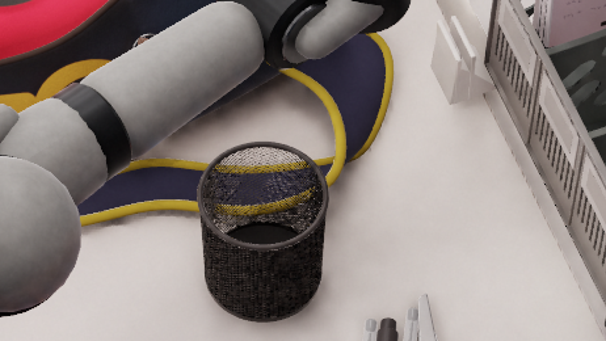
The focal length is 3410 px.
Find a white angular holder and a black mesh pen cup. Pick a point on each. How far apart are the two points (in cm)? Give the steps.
White angular holder: pixel (453, 49), depth ≈ 245.3 cm
Black mesh pen cup: pixel (244, 257), depth ≈ 231.4 cm
Difference in the image plane ≈ 20.9 cm
Depth difference = 245.3 - 231.4 = 13.9 cm
Distance = √(difference in the image plane² + depth difference²) = √(20.9² + 13.9²) = 25.1 cm
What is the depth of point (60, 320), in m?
2.38
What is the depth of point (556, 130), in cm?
239.4
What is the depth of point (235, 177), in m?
2.44
